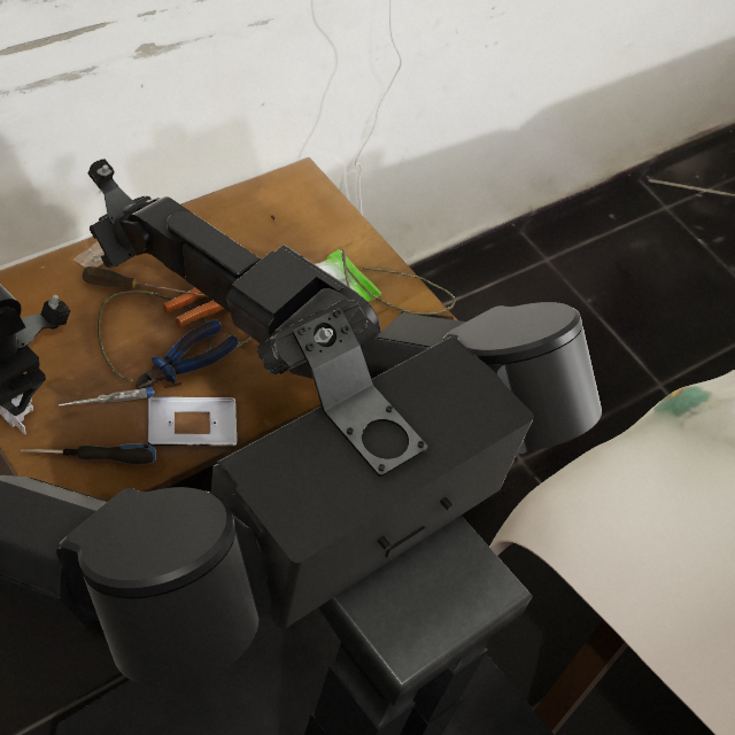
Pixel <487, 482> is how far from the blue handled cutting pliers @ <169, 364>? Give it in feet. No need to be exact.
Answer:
2 ft.
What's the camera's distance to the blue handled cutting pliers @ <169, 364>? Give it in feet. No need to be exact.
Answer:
5 ft.
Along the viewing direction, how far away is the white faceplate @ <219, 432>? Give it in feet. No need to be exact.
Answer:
5 ft.
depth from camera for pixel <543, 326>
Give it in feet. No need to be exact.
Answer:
3 ft.
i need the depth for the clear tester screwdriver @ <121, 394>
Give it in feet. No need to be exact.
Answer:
5 ft.
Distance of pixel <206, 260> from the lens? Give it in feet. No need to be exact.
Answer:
5 ft.
